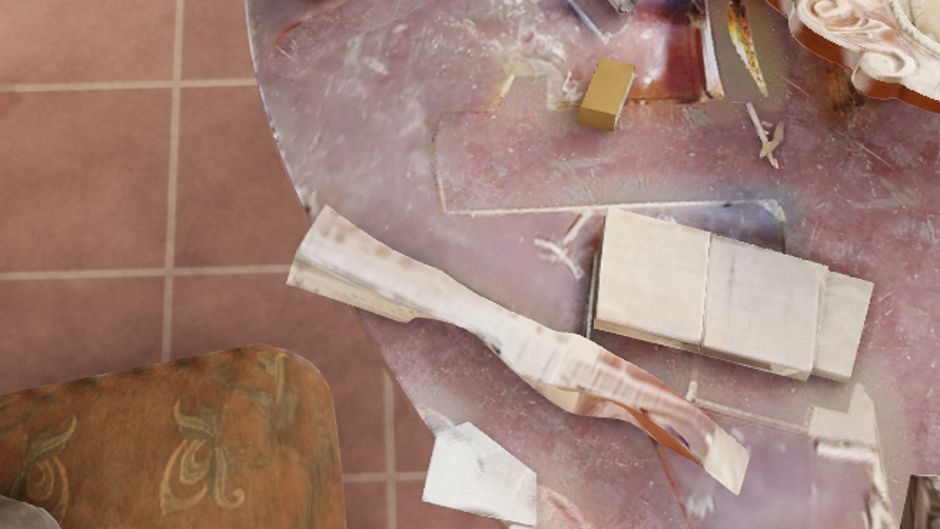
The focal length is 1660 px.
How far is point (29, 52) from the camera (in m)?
2.336
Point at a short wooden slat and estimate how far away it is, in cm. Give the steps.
Pixel: (760, 330)
Endpoints: (599, 267), (861, 332)
Span in pixels = sqrt((861 - 599)**2 + (332 - 267)**2) = 270 px
Real span ~ 20.5 cm
Depth = focal length * real span / span in pixels = 1660 * 20.5 / 270 = 126.0 cm
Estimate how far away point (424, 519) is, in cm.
203.1
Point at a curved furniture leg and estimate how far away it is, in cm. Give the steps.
Pixel: (605, 376)
Endpoints: (302, 242), (748, 450)
Span in pixels = sqrt((748 - 302)**2 + (450 - 242)**2) = 492 px
Real span ~ 37.1 cm
Depth = focal length * real span / span in pixels = 1660 * 37.1 / 492 = 125.2 cm
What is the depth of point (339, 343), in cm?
213.5
